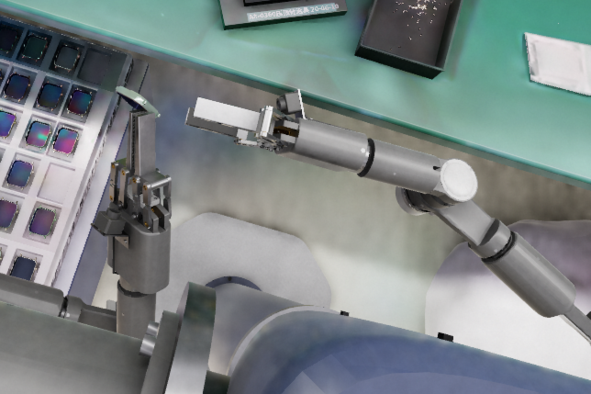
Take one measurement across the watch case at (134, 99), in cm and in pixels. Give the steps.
Physical size ≈ 5.7 cm
Endpoints: (116, 87), (159, 116)
Apparent size = sqrt((159 - 116)^2 + (116 - 87)^2) = 52 px
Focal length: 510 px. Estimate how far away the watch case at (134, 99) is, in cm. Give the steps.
Distance from the camera = focal length * physical size / apparent size = 510 * 5.7 / 52 = 55.9 cm
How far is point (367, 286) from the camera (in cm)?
138.9
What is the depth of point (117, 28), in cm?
67.7
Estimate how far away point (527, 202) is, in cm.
150.9
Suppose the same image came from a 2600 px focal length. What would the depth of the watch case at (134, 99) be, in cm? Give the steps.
Distance from the camera = focal length * physical size / apparent size = 2600 * 5.7 / 52 = 285.0 cm
